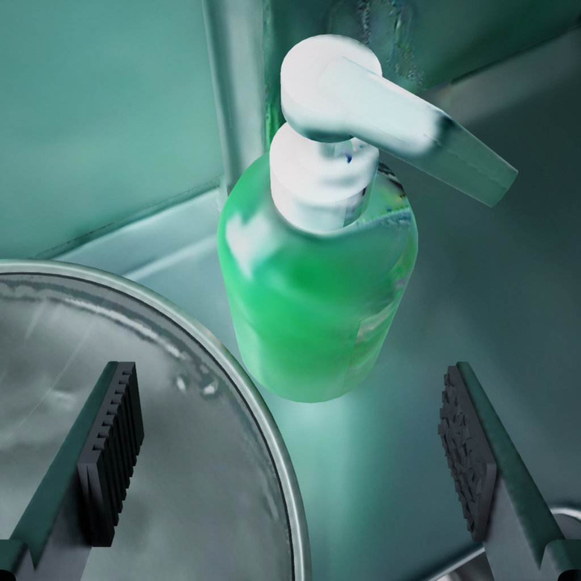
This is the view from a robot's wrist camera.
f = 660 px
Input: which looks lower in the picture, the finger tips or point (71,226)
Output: In the picture, the finger tips appear lower than point (71,226).
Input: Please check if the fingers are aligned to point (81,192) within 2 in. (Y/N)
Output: N
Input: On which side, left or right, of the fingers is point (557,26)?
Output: The answer is right.
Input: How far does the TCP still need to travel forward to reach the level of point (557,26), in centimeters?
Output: 25.3 cm or so.
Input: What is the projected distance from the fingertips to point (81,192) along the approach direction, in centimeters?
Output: It's 14.2 cm.
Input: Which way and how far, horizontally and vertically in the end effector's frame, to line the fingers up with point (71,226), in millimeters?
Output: Move 104 mm left and 10 mm down.
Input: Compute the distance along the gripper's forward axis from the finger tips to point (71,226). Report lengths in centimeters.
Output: Approximately 15.2 cm.
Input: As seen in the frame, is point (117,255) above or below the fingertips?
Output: Point (117,255) appears above the fingertips in the frame.
